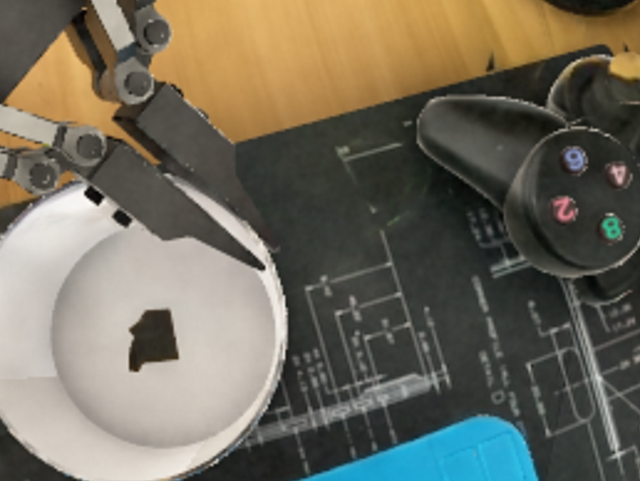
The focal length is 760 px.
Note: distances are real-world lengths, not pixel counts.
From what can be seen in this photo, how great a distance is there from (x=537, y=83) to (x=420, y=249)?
0.09 metres

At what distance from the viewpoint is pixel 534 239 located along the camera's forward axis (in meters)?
0.25

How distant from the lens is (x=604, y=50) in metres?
0.31

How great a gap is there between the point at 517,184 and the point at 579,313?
7.0 cm

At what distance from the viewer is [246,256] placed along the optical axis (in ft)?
0.69

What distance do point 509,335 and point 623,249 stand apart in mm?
59

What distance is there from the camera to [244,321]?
10.31 inches

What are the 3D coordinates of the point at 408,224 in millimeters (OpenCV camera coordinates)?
(34, -6, 291)

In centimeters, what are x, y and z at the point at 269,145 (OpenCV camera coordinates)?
(-2.0, -3.7, 29.2)

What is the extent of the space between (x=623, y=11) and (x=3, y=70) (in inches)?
10.77

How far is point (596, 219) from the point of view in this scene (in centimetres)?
24.9

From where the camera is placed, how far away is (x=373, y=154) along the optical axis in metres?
0.29

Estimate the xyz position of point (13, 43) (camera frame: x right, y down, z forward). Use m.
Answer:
(-0.069, -0.044, 0.158)

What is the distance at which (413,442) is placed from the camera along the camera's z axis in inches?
10.77

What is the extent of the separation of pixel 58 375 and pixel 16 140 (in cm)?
9.8

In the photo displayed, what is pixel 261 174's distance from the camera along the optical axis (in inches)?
11.41

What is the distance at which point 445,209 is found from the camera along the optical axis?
293 millimetres
